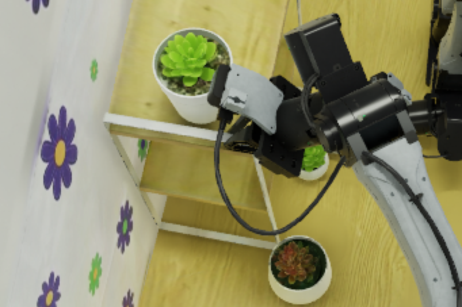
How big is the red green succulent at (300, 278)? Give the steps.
Actual span ≈ 10.6 cm
Endpoints: (300, 235), (300, 303)
Span in pixels = 303 - 235 = 68 px
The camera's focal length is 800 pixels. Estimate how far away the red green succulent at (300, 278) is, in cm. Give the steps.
Depth = focal length * actual span / span in pixels = 800 * 10.6 / 68 = 124.7 cm
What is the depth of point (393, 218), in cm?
77.3
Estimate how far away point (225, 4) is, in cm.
104.8
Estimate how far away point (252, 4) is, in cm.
104.7
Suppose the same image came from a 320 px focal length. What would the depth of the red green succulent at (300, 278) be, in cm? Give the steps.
Depth = focal length * actual span / span in pixels = 320 * 10.6 / 68 = 49.9 cm
